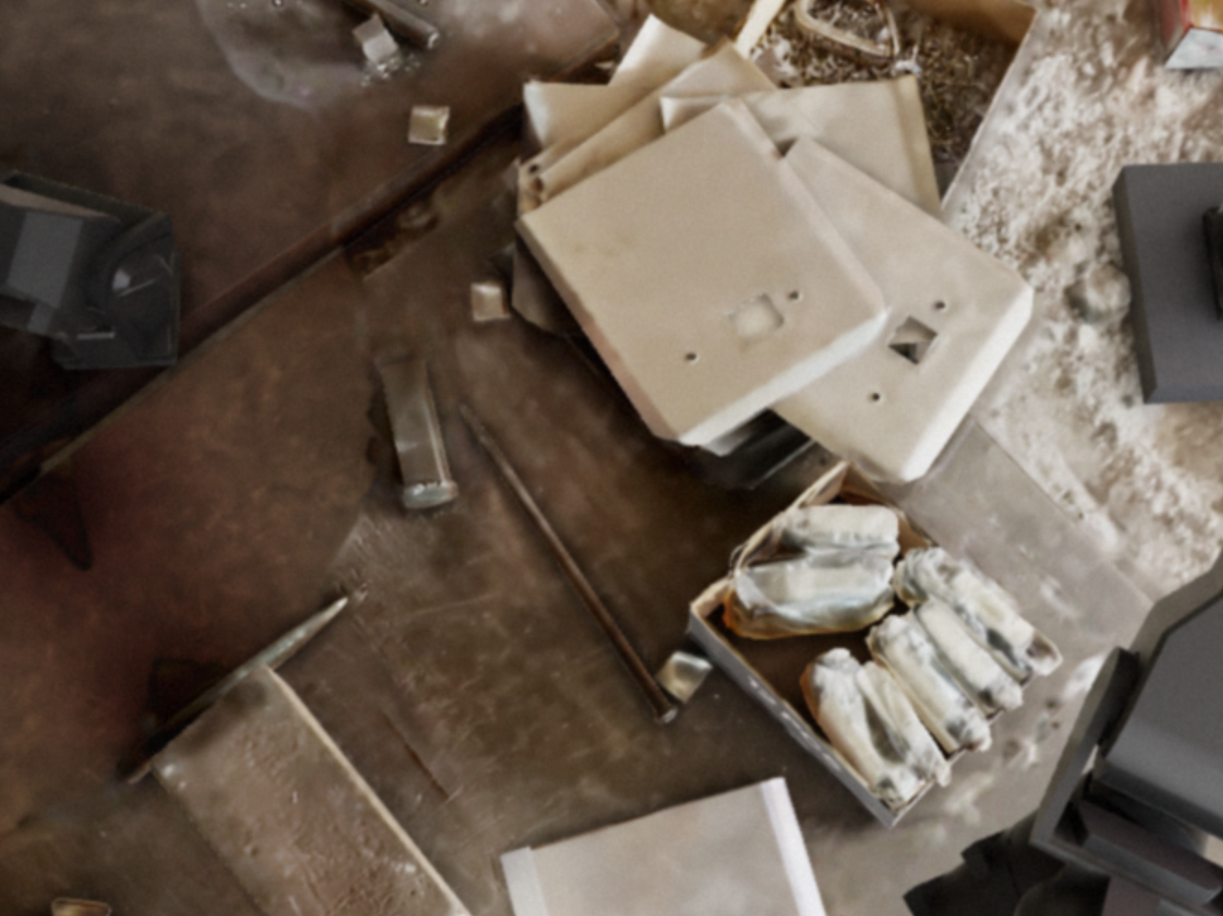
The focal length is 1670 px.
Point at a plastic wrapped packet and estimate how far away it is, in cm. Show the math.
Position in the image: (854, 519)
Endpoints: (781, 529), (897, 535)
Size in pixels = sqrt((897 - 781)^2 + (535 - 529)^2) = 116 px
Physical size ≈ 5.9 cm
Depth = focal length * physical size / size in pixels = 1670 * 5.9 / 116 = 84.9 cm
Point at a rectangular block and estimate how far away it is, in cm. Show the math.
Position in the image: (250, 780)
Endpoints: (247, 890), (373, 790)
Size in pixels = sqrt((373 - 247)^2 + (890 - 790)^2) = 161 px
Physical size ≈ 7.2 cm
Depth = focal length * physical size / size in pixels = 1670 * 7.2 / 161 = 74.7 cm
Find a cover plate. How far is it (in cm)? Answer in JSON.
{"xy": [924, 270], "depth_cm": 91.1}
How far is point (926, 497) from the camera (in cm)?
91.2
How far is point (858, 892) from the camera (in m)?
0.85
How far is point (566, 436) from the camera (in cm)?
91.1
